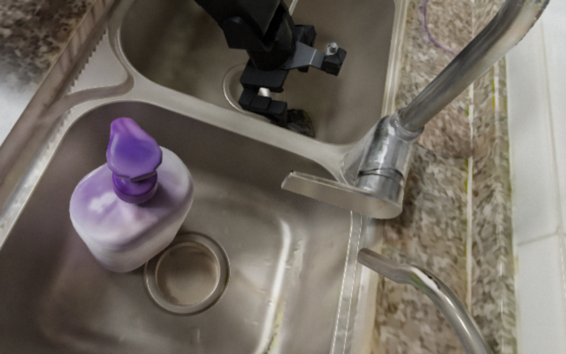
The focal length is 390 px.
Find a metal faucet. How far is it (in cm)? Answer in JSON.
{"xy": [372, 196], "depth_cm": 34.8}
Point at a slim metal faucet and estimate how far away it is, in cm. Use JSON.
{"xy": [397, 271], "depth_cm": 19.0}
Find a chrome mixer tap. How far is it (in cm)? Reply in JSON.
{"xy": [485, 50], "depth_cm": 27.3}
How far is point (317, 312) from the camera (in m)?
0.451
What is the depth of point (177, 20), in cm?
68.4
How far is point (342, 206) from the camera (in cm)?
38.0
